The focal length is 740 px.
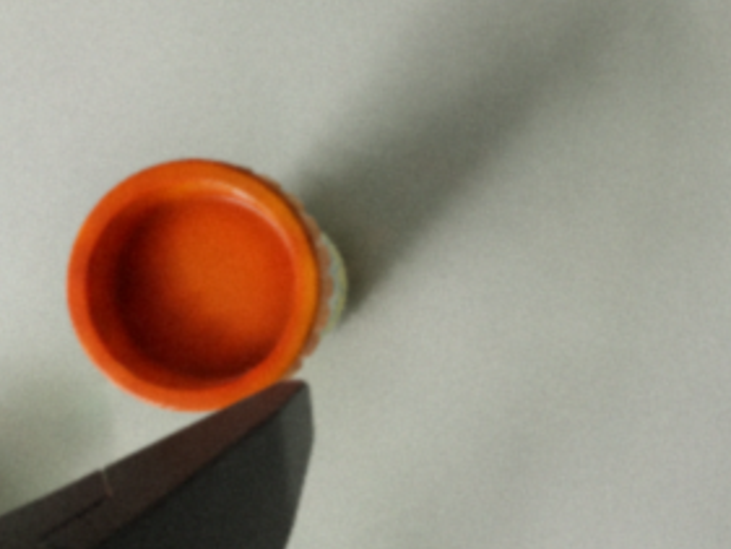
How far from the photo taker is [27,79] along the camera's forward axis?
0.222 meters

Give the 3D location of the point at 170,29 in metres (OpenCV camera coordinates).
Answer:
(-0.050, -0.066, 0.215)

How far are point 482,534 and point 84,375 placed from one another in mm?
115

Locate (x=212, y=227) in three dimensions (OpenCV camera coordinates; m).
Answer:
(-0.030, -0.010, 0.163)

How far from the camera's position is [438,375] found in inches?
7.87

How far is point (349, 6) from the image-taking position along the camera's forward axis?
0.206m

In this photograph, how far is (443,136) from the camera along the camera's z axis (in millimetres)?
201

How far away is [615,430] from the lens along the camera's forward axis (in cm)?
19.1

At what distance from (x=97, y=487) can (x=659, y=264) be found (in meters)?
0.155

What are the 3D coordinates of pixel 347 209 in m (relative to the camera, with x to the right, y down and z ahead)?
(-0.003, -0.018, 0.205)

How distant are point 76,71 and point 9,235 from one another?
4.8 cm

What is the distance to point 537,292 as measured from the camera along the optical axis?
0.195 metres

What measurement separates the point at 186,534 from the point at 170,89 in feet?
0.525

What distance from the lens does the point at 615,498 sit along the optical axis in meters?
0.190

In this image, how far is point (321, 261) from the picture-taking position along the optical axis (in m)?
0.151

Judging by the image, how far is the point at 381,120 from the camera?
20.4 cm
